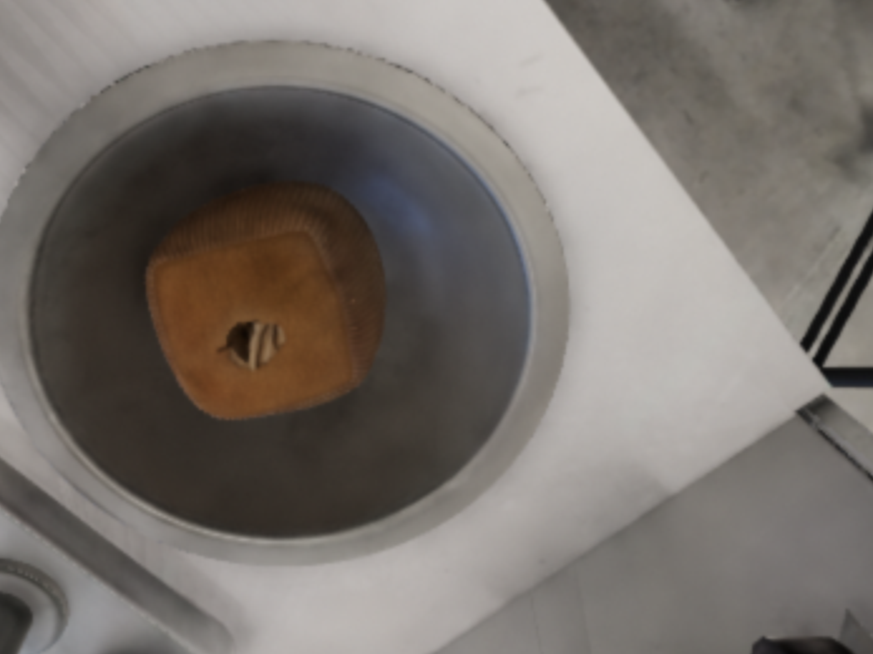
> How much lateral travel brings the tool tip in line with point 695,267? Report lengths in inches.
right: 4.3 inches
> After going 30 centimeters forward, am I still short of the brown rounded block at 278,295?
no
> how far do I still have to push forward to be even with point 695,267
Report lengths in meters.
around 0.130 meters
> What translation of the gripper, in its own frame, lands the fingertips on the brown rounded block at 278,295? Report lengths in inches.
left: 0.4 inches, down: 0.4 inches and forward: 5.2 inches
